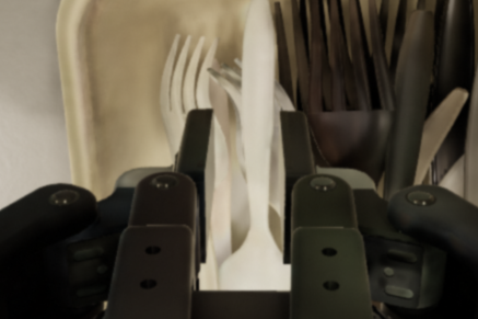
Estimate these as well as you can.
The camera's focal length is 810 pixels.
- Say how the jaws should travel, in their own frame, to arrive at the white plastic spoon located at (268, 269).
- 6 mm right, 71 mm down and 52 mm forward to reach the white plastic spoon located at (268, 269).
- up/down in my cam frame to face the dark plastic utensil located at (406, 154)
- It's down.
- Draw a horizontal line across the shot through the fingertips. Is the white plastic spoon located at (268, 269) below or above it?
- In the shot, the white plastic spoon located at (268, 269) is below the fingertips.
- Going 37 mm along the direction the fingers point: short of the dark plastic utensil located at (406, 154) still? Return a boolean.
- true
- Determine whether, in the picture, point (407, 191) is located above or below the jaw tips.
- In the picture, point (407, 191) is below the jaw tips.
